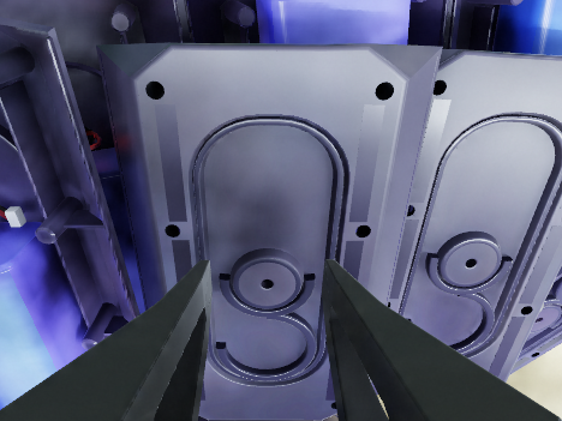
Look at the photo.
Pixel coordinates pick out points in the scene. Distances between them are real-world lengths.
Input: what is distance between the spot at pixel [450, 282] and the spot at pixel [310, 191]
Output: approx. 8.9 cm
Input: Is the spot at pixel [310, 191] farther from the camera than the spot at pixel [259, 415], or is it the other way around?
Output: the spot at pixel [259, 415]
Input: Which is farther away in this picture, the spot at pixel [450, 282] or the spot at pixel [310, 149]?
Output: the spot at pixel [450, 282]
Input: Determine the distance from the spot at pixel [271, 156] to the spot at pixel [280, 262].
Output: approx. 4.1 cm
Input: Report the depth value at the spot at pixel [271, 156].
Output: approx. 13.4 cm
